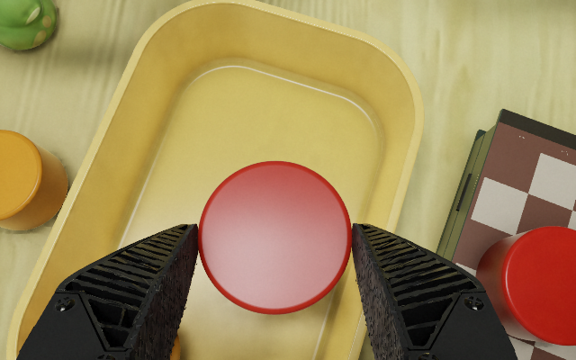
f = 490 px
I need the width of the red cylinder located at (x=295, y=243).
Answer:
5.3 centimetres.
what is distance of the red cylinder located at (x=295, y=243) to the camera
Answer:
17.0 centimetres.
